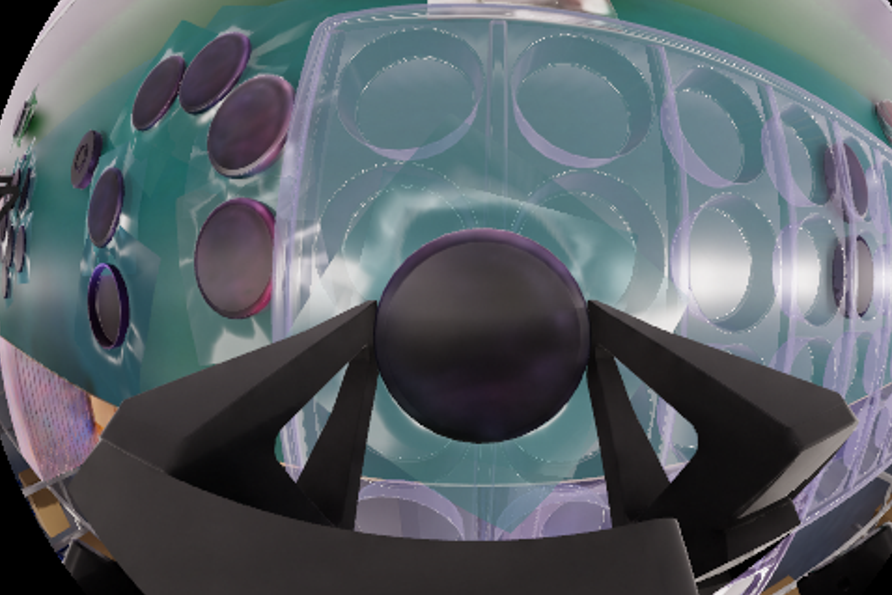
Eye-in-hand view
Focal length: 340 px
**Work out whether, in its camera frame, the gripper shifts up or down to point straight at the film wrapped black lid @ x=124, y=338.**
Down

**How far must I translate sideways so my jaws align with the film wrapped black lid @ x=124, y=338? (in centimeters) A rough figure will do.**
25 cm to the left

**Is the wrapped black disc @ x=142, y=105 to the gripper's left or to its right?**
Left

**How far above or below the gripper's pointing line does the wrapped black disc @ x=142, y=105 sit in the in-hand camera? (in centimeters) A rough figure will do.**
10 cm up

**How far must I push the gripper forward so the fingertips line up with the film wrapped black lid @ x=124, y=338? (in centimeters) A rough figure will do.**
Roughly 3 cm

